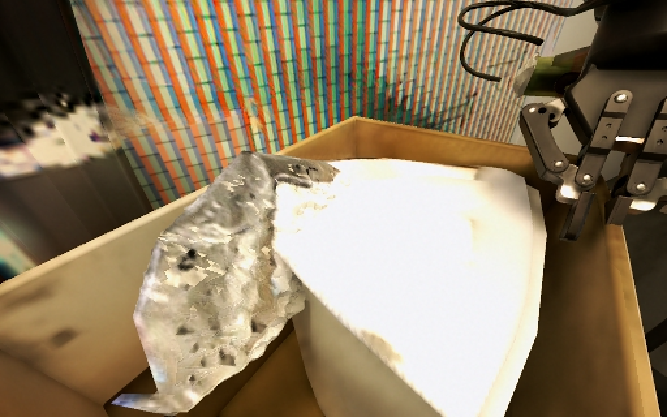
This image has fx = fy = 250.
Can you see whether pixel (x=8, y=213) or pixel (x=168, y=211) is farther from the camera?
In this photo, of pixel (x=8, y=213) and pixel (x=168, y=211), the more distant one is pixel (x=8, y=213).
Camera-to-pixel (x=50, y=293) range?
Pixel (x=50, y=293) has a depth from the camera of 0.160 meters.
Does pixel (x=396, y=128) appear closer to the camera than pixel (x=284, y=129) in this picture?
Yes
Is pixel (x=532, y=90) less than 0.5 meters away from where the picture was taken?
Yes
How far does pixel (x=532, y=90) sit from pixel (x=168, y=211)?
The 3D distance between pixel (x=168, y=211) and pixel (x=532, y=90) comes to 0.389 meters.
